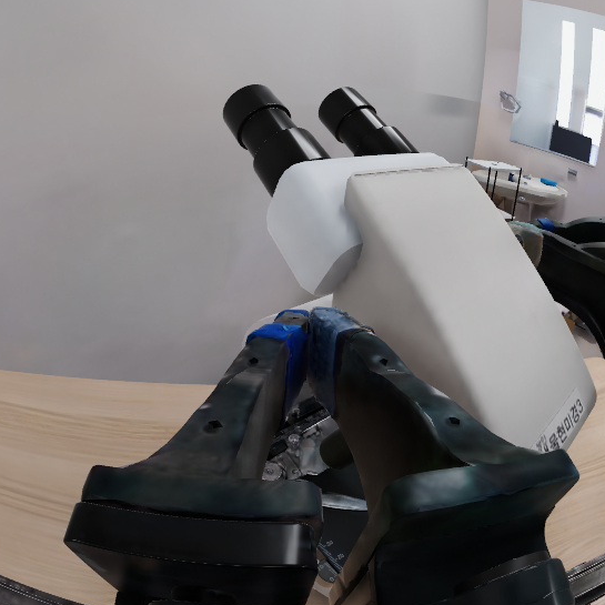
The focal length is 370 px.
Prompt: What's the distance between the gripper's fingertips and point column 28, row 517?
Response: approx. 0.439 metres

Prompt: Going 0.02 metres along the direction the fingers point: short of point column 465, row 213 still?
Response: yes

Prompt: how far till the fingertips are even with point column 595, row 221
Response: approx. 0.048 metres

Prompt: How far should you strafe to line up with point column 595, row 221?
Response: 0.164 metres right

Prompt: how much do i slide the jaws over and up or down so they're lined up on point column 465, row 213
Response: 0.067 metres right, 0.025 metres up

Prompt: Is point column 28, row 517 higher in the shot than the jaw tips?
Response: no

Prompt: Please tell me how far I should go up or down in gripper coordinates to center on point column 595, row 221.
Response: 0.024 metres up

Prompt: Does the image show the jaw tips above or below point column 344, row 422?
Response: above

